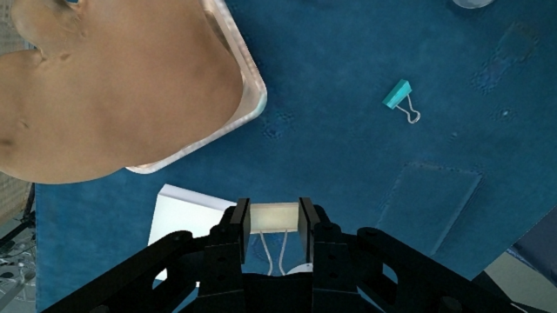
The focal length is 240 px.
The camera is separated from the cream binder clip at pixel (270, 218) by 6.1 in.
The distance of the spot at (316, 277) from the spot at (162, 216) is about 11.6 in.
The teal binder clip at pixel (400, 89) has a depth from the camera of 10.4 in.
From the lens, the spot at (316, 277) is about 2.8 in away.
